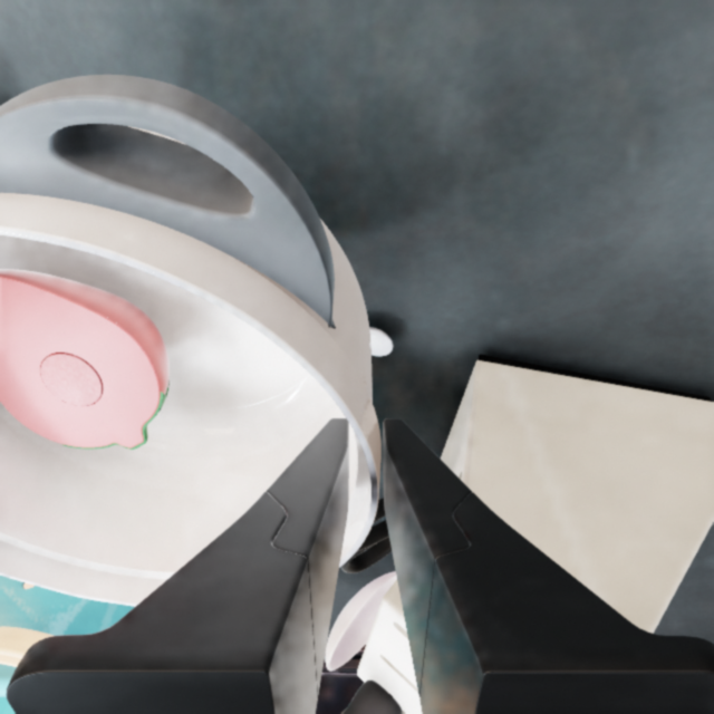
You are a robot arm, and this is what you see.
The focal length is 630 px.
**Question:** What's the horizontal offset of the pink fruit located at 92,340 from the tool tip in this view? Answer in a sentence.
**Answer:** The off-center distance of the pink fruit located at 92,340 from the gripper centerline is 2.5 in left.

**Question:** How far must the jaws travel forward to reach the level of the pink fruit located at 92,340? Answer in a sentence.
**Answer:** Counting only the direction the gripper points, the pink fruit located at 92,340 is ahead of the jaw tips by 0.6 in.

